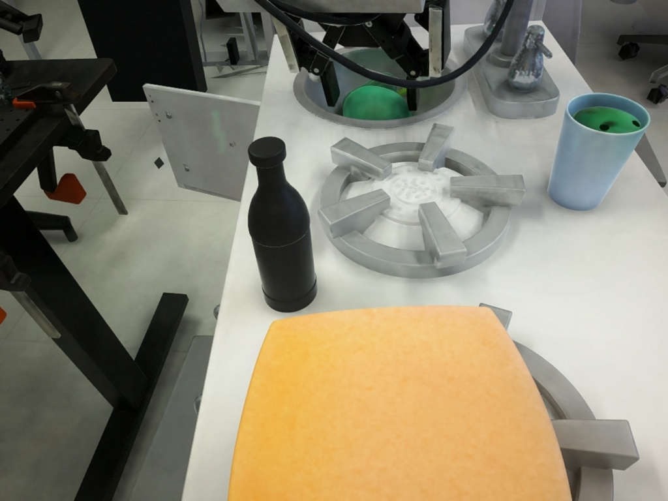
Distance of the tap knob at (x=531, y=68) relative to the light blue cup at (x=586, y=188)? Straight line: 0.137 m.
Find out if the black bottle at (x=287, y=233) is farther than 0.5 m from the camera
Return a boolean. False
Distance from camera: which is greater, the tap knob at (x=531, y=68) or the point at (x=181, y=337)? The point at (x=181, y=337) is more distant.
